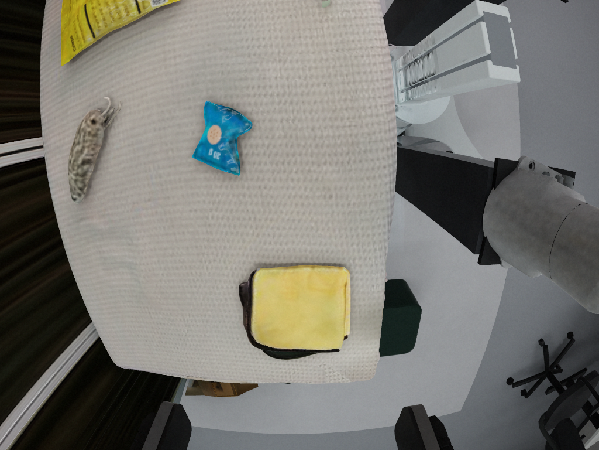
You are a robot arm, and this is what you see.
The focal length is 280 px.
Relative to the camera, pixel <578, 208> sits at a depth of 20.9 centimetres.
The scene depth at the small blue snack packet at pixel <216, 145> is 33.5 centimetres.
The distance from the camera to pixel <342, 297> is 39.4 centimetres.
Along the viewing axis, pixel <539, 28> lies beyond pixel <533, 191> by 47.4 centimetres.
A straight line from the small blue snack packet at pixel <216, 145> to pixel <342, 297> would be 27.0 centimetres long.
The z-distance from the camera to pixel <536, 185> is 28.2 centimetres.
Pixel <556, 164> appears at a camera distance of 96.3 centimetres.
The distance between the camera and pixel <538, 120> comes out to 91.0 centimetres.
